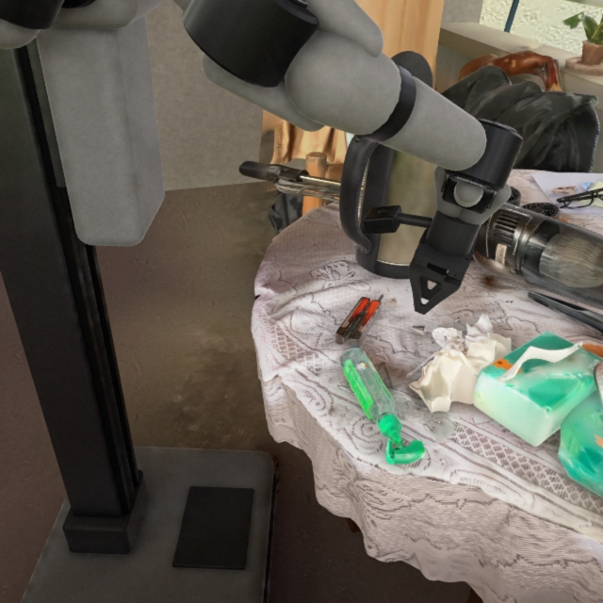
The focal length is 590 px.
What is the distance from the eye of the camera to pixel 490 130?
57.2cm

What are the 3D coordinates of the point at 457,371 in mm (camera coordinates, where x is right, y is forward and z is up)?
(182, 688, -82)

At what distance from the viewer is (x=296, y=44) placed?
0.428 m

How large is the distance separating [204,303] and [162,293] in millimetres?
192

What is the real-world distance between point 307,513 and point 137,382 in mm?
741

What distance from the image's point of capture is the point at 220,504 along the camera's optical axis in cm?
132.1

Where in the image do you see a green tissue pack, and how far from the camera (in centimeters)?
(521, 390), 64.9 centimeters

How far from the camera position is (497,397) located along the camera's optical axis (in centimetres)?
67.0

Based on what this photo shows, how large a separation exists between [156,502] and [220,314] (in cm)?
102.8

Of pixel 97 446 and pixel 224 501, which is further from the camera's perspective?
pixel 224 501

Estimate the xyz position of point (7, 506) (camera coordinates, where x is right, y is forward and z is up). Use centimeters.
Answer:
(-76.3, 153.3, -53.1)

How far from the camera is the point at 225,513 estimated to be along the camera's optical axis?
1.303 meters

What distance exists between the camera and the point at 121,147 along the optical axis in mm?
733

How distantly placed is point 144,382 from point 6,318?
2.232ft

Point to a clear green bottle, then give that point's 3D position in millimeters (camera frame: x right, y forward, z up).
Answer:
(368, 392), at (77, 678, -104)

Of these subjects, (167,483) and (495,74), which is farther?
(495,74)

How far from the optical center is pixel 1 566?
54.93 inches

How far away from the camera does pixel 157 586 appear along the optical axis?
116.6cm

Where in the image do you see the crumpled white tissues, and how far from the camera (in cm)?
(443,388), 69.7 cm

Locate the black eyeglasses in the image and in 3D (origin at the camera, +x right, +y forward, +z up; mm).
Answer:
(581,201), at (563, 1189, 202)
